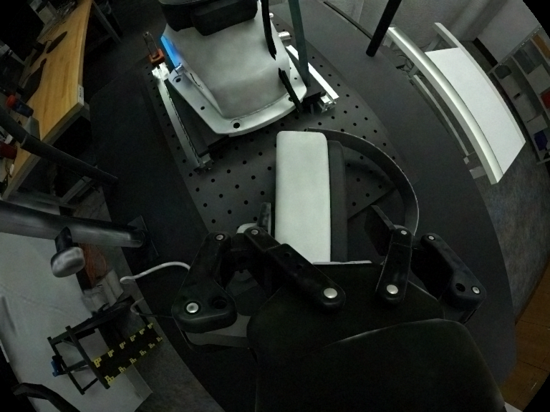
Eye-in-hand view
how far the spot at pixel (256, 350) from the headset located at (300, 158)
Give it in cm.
approximately 19.0 centimetres
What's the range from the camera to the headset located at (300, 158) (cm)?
approximately 22.3 centimetres
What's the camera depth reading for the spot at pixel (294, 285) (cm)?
approximately 8.1 centimetres
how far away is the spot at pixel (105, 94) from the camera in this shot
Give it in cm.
approximately 34.5 centimetres
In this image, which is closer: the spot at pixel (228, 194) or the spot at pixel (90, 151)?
the spot at pixel (228, 194)
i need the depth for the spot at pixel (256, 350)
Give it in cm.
approximately 6.3 centimetres
